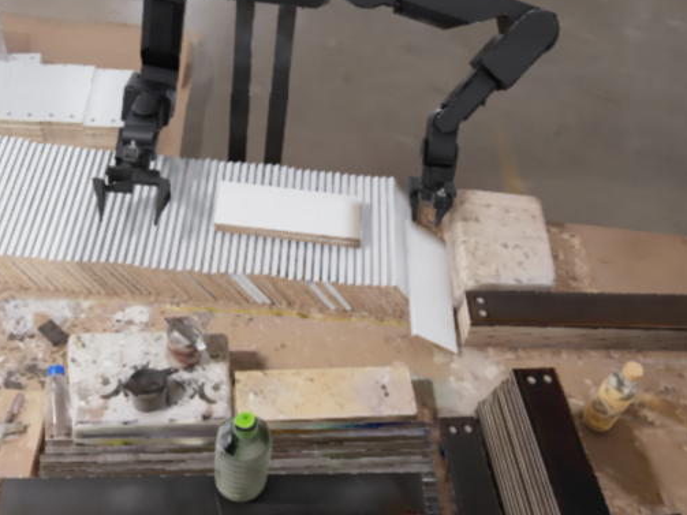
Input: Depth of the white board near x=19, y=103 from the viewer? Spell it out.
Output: Two hundred fifty-nine centimetres.
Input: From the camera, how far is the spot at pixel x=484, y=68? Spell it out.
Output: One hundred sixty-seven centimetres.
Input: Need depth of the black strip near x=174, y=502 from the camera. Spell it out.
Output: One hundred twenty-three centimetres.
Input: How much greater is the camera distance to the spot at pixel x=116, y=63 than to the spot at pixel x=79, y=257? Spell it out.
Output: One hundred sixty-five centimetres.
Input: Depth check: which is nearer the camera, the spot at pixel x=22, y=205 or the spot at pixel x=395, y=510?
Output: The spot at pixel x=395, y=510.
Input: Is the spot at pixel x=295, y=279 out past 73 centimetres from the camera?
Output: Yes.
